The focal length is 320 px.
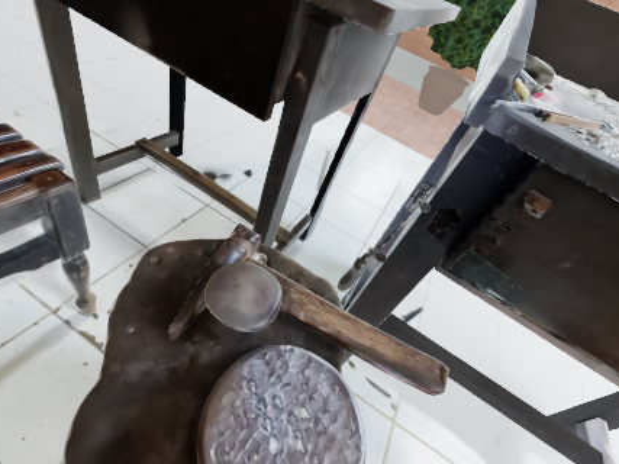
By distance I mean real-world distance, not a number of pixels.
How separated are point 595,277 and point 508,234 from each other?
0.09 m

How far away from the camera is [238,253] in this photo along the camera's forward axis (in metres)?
0.26

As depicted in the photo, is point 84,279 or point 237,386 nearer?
point 237,386

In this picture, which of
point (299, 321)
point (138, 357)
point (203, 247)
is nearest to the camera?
point (138, 357)

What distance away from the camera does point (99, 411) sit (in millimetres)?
191

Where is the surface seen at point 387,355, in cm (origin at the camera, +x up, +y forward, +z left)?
(-9.8, 25.3, -6.0)

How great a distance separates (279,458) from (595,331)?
37.7 cm

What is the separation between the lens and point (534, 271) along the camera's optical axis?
36.5cm

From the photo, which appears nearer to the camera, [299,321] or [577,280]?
[299,321]

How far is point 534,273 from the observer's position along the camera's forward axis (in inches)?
14.40

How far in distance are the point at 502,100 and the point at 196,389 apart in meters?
0.34

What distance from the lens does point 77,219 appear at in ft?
1.96

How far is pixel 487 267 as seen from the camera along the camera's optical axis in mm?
385

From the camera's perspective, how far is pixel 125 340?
222 mm

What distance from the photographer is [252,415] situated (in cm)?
19.8

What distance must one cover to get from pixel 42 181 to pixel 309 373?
58.4 centimetres

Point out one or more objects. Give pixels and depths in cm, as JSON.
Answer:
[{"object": "wooden handled hammer", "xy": [384, 344], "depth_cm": 25.9}]

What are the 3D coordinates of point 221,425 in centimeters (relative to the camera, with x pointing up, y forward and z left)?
(-11.7, 18.8, 5.4)
